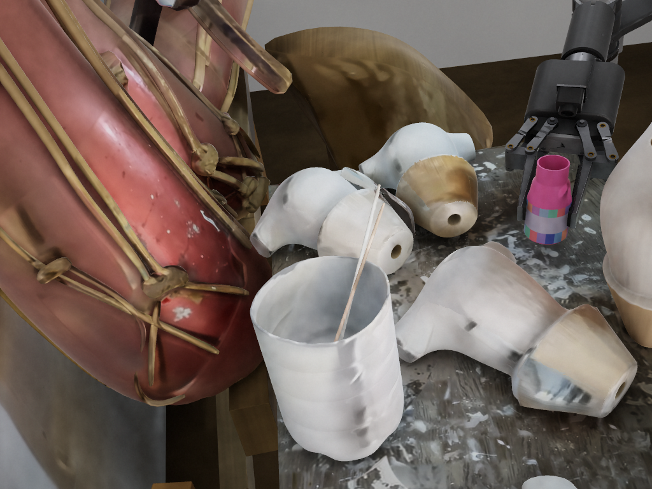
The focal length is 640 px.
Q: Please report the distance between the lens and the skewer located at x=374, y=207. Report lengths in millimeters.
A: About 462 mm
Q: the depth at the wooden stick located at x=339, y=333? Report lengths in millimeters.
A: About 460 mm
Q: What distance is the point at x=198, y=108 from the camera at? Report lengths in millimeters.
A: About 890 mm
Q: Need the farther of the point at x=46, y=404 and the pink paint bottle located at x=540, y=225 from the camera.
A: The point at x=46, y=404
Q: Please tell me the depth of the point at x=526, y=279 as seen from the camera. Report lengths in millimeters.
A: About 517 mm
